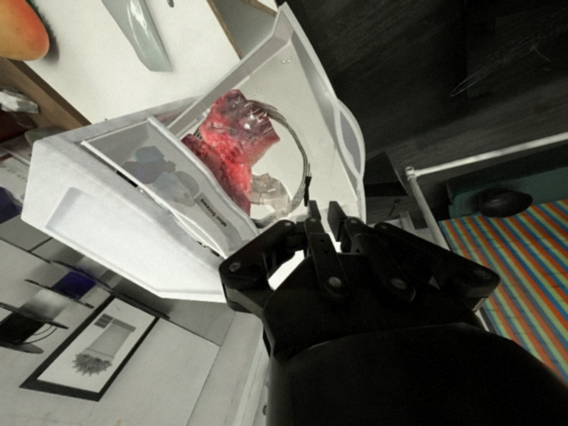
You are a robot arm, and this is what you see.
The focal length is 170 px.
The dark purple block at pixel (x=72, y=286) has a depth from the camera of 58.5 cm.
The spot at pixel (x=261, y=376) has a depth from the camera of 100.8 cm.
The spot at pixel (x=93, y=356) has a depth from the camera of 72.9 cm.
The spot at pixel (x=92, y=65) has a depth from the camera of 22.7 cm.
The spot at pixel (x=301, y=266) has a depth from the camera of 8.6 cm.
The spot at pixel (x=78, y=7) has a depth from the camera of 18.8 cm.
